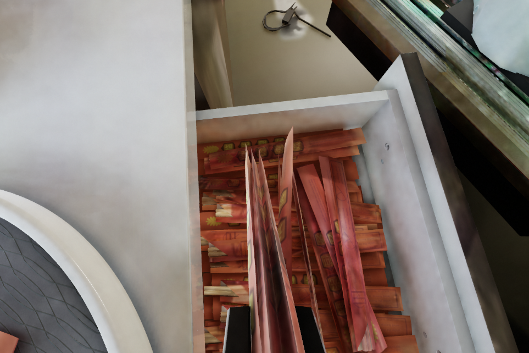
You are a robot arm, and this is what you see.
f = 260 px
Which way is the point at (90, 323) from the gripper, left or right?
left

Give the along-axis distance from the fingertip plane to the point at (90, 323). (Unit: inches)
2.9 inches

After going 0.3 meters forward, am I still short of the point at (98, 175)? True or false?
false

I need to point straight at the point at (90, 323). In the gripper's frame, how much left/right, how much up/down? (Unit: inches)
4.5 inches to the left, then 3.2 inches down

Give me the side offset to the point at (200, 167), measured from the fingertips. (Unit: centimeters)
7.7 centimeters to the left

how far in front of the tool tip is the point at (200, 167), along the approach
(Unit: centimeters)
29.2 centimeters

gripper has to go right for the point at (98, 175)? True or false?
false

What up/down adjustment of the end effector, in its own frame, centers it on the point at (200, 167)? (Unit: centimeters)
3.9 centimeters down

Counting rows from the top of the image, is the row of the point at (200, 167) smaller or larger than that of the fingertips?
smaller

